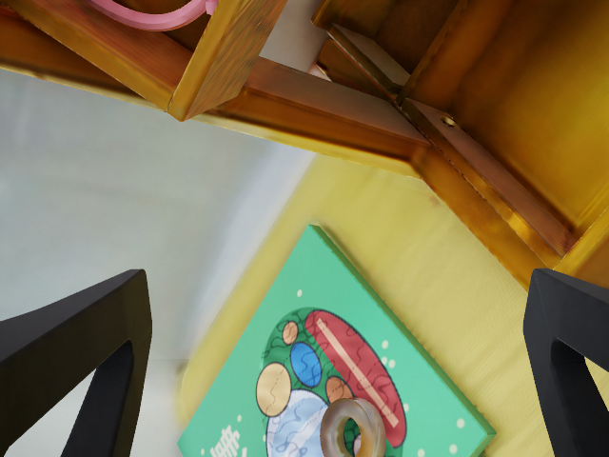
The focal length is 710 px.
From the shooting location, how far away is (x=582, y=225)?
337 mm

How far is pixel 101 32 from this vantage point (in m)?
0.242

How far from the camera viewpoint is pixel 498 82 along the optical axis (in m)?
0.386

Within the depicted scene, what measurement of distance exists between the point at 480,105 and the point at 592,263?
5.08 inches

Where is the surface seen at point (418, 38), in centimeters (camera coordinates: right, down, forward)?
(7.0, -11.7, 43.4)

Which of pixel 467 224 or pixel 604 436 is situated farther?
pixel 467 224

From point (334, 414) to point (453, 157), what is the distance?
0.173 meters

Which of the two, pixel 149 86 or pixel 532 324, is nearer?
pixel 532 324

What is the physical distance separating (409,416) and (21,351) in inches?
13.50

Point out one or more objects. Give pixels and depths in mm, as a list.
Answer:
- tape roll (371, 420): 404 mm

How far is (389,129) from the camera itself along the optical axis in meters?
0.356

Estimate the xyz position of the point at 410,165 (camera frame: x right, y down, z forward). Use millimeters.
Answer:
(56, -33, 371)

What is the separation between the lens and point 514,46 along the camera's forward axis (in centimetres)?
38.1

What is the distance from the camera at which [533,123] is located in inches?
14.45

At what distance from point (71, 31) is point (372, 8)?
0.835 ft

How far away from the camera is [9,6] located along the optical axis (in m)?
0.235

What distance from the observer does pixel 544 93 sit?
14.33 inches

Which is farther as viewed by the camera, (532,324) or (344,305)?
(344,305)
